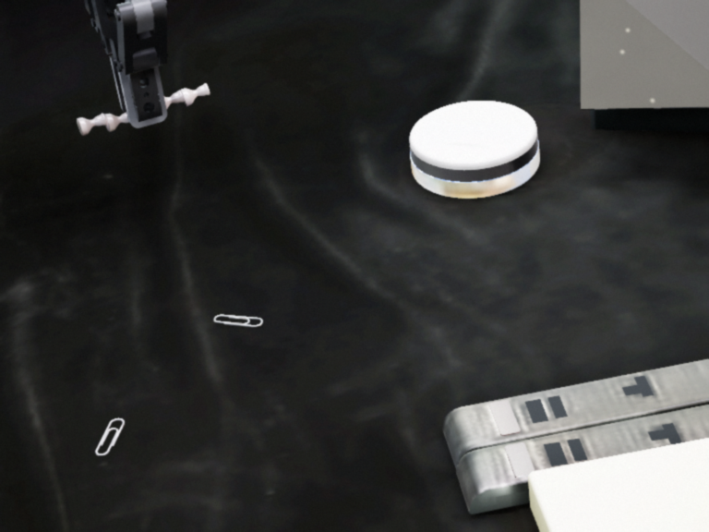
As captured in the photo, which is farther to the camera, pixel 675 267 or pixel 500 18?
pixel 500 18

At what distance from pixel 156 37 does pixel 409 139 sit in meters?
0.16

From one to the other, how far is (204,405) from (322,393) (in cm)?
5.8

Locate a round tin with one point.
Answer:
(503,185)

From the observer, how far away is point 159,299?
35.28 inches

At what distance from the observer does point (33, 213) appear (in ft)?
3.23

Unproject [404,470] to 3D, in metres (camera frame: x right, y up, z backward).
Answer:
(0.023, -0.093, -0.759)

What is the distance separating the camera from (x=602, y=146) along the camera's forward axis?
97.5 centimetres

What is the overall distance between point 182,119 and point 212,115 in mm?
20

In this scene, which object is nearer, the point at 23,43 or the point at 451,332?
the point at 451,332

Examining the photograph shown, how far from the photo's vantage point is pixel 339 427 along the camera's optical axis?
0.79 metres

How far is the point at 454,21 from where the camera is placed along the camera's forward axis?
1132mm

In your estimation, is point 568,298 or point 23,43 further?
point 23,43

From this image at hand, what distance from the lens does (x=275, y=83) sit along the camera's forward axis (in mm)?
1087

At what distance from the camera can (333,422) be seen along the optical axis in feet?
2.60

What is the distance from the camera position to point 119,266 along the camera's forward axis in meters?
0.93

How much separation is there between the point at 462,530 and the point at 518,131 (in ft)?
0.99

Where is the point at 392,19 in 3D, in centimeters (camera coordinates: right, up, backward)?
(2.6, 16.9, -114.5)
